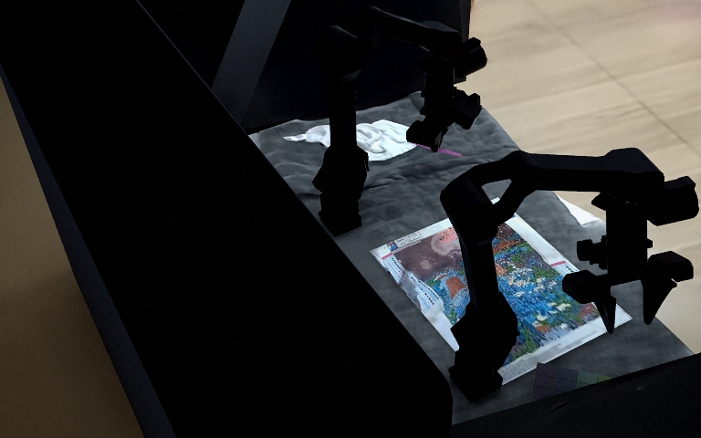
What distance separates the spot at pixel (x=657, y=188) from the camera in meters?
about 1.16 meters
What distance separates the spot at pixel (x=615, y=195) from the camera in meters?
about 1.17 meters
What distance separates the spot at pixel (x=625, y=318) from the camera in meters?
about 1.47 meters
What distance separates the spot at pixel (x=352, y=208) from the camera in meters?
about 1.66 meters
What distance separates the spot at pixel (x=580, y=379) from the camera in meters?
about 1.33 meters
